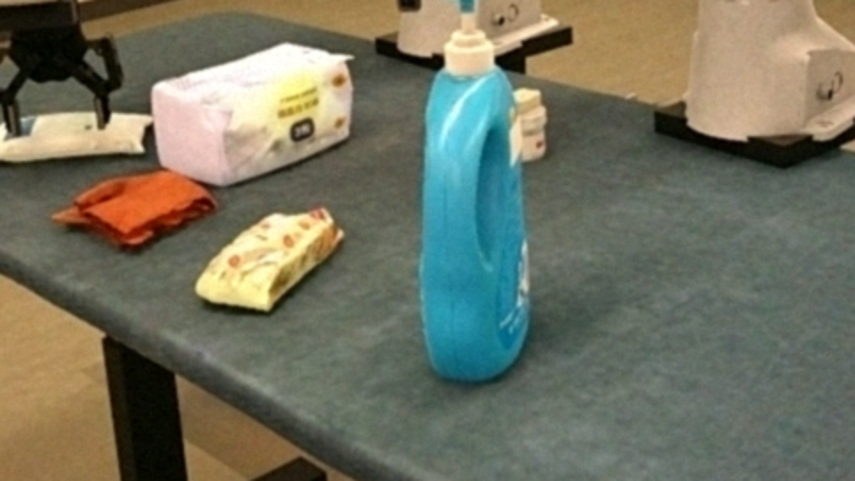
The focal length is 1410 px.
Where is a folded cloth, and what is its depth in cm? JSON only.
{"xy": [133, 221], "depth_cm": 130.0}
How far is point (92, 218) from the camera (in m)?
1.339
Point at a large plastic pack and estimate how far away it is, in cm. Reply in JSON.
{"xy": [255, 135], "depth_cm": 144.5}
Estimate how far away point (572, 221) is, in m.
1.296
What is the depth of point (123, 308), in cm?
118.3
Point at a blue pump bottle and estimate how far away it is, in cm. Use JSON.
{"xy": [457, 308], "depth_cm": 99.8}
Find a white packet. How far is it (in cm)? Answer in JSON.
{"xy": [59, 144], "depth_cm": 155.7}
